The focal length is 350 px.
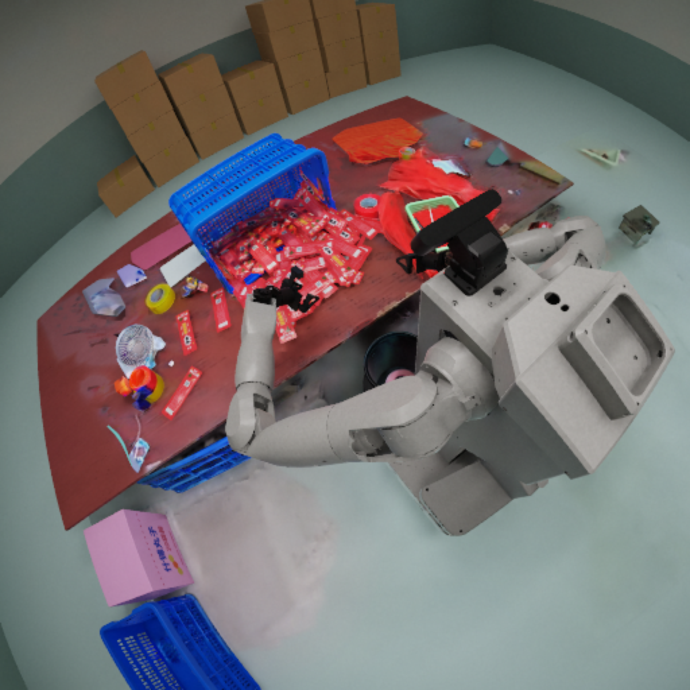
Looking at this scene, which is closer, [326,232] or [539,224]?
[326,232]

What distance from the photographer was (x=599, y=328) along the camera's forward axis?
1.225 feet

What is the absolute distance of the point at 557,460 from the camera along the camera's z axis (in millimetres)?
381

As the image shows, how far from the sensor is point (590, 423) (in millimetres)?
343

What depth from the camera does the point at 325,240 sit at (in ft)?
4.93

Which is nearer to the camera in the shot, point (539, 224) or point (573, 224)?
point (573, 224)

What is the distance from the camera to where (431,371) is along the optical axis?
575 millimetres

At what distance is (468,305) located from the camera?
0.52 metres

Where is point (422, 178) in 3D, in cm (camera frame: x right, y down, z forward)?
(40.2, -86.4, 166.0)

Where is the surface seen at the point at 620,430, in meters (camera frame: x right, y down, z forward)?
(0.343, 0.107, 0.336)

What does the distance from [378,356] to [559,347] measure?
40.20 inches

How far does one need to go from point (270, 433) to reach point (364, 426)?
24.0 cm

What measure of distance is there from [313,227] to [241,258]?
35.4 cm

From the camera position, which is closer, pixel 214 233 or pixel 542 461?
pixel 542 461

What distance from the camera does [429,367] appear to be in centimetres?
57.5

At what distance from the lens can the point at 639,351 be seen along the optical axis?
36.0 centimetres

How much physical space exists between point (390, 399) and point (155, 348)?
1246 mm
